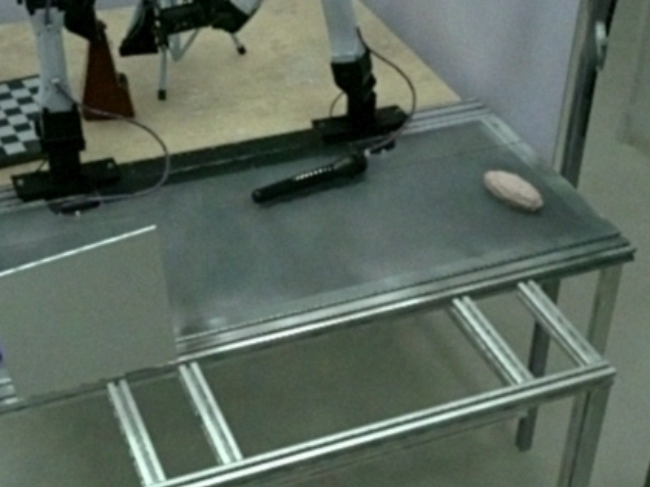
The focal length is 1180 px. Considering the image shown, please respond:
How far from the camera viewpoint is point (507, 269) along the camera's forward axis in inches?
80.87

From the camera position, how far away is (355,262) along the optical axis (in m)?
2.060

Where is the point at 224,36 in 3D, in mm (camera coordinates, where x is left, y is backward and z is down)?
(236, -2782, -486)

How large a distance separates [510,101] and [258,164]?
21.43 inches

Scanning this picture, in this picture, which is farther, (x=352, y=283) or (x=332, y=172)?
(x=332, y=172)

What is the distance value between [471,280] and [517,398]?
296mm

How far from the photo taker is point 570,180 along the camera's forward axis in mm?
2317

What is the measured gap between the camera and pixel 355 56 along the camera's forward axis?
231.6 centimetres

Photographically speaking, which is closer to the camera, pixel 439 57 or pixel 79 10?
pixel 79 10

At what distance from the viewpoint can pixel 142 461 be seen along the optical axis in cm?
166.2

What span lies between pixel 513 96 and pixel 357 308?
0.701 metres

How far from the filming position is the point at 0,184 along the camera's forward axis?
224.1cm

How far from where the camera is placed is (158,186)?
218.0cm

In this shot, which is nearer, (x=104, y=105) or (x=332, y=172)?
(x=332, y=172)

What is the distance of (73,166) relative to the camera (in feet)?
7.172

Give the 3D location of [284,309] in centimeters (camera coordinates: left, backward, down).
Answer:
(6.6, -194.7, 11.0)

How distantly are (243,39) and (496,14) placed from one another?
0.648 meters
